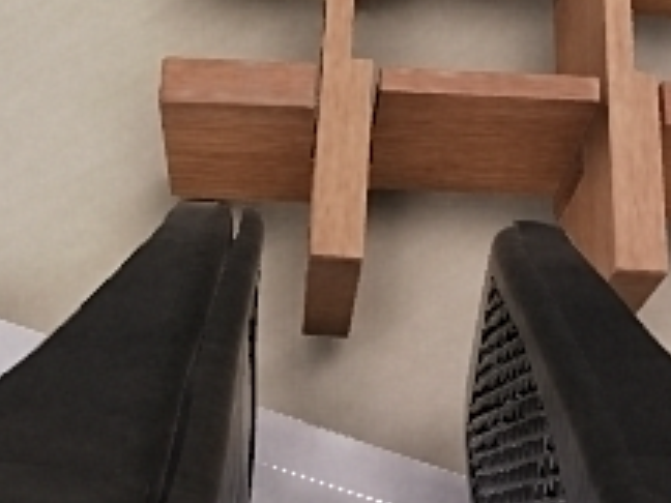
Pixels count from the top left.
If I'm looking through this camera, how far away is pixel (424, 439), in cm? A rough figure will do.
16 cm

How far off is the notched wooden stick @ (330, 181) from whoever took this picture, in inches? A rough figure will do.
6 in

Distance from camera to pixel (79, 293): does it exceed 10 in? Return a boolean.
False

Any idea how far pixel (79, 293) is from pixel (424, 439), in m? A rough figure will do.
0.05 m

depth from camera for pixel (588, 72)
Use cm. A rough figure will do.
16 cm

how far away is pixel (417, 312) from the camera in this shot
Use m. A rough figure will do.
0.17 m

